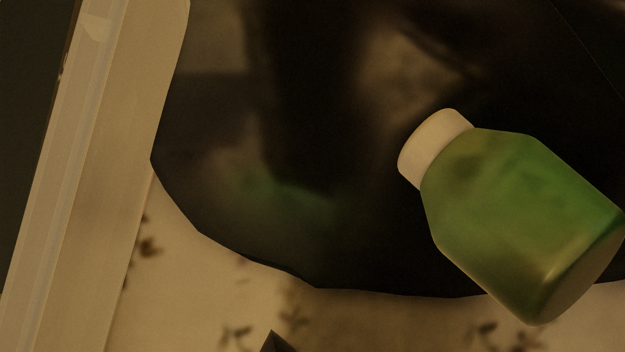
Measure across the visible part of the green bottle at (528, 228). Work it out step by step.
Physical size ≈ 7.2 cm
Opposite edges: (440, 151), (592, 284)
Apparent size = √((592 - 440)² + (284 - 151)²) = 202 px
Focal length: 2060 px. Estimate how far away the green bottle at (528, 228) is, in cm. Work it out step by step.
Distance = focal length · physical size / apparent size = 2060 · 7.2 / 202 = 73.4 cm
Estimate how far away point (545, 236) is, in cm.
69.4
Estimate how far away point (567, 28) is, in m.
0.818
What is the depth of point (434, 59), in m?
0.819
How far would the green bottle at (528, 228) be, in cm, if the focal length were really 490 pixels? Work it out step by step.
Distance = focal length · physical size / apparent size = 490 · 7.2 / 202 = 17.5 cm
